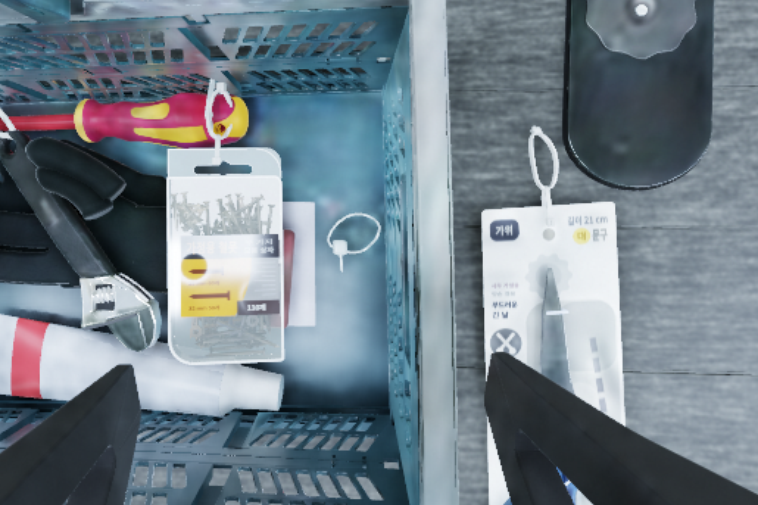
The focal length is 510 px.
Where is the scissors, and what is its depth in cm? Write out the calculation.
Pixel: (532, 318)
Endpoints: (482, 280), (618, 274)
Apparent span = √((618 - 482)² + (280 - 274)²) = 136 px
Physical span ≈ 7.4 cm
Distance from the camera = focal length × physical span / apparent span = 510 × 7.4 / 136 = 27.8 cm
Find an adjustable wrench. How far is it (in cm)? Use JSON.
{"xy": [112, 286], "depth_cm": 28.1}
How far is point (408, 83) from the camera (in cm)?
16.5
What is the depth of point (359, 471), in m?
0.222
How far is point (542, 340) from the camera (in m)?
0.281
